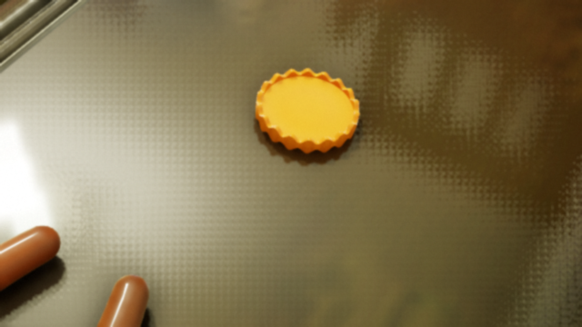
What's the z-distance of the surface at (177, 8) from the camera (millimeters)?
293 millimetres
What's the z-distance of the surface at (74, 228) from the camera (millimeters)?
226 millimetres
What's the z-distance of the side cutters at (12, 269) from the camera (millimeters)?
206 millimetres
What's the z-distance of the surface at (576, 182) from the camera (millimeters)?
259 millimetres
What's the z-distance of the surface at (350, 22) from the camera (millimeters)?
299 millimetres
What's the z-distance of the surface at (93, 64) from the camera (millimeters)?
269 millimetres
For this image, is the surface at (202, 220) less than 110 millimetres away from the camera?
no
